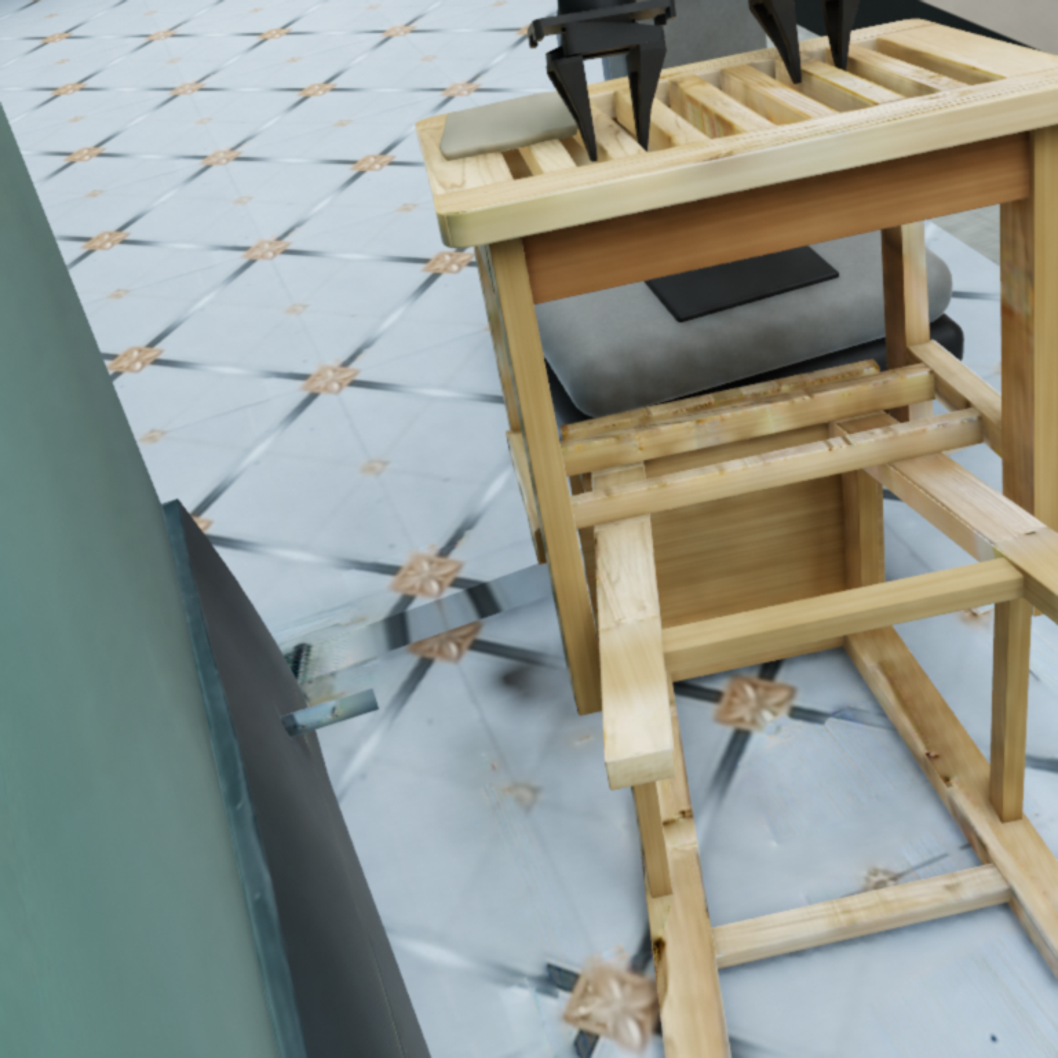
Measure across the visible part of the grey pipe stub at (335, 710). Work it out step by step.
True size ≈ 8.7 cm
Opposite edges: (284, 727), (376, 698)
Size in pixels = sqrt((376 - 284)^2 + (727 - 698)^2) = 96 px
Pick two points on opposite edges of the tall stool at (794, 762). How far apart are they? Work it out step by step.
True size ≈ 33.6 cm
Opposite edges: (632, 797), (1027, 714)
Size in pixels = sqrt((1027 - 632)^2 + (797 - 714)^2) = 404 px
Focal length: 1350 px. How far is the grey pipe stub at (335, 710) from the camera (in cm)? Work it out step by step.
Depth = focal length * true size / size in pixels = 1350 * 8.7 / 96 = 122.3 cm
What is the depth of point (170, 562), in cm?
114.2
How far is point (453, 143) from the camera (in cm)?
104.6
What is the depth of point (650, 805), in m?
1.125
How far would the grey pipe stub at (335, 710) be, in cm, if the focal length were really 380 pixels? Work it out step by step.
Depth = focal length * true size / size in pixels = 380 * 8.7 / 96 = 34.4 cm
